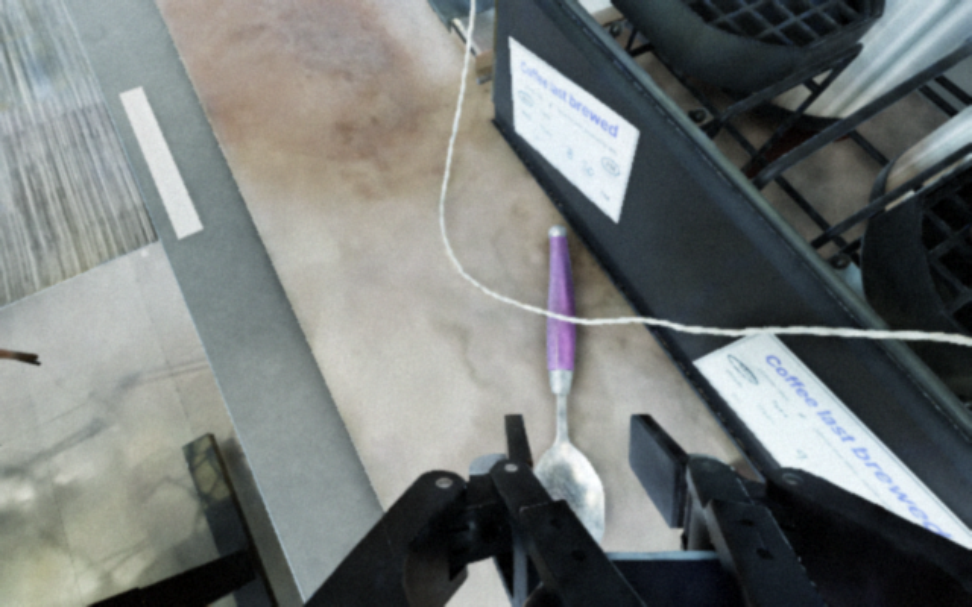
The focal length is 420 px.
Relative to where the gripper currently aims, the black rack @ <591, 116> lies 1.2 centimetres right and 13.1 centimetres up.
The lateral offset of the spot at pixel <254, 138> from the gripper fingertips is 18.1 centimetres left.
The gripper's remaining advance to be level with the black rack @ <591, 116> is 3.9 centimetres.
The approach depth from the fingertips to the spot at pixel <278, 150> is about 11.9 centimetres.
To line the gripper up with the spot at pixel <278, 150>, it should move 16.5 centimetres left and 13.4 centimetres up.
